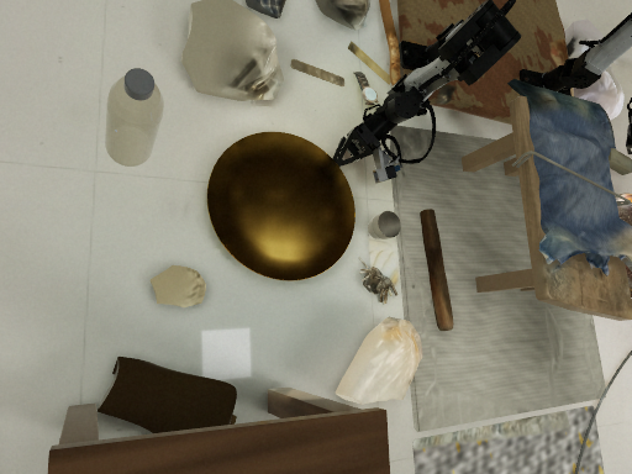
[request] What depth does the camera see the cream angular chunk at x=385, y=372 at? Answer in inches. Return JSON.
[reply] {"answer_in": 39.1}
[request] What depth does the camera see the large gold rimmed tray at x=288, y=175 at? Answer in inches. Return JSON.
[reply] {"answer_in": 40.2}
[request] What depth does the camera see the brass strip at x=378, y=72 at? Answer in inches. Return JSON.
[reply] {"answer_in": 48.7}
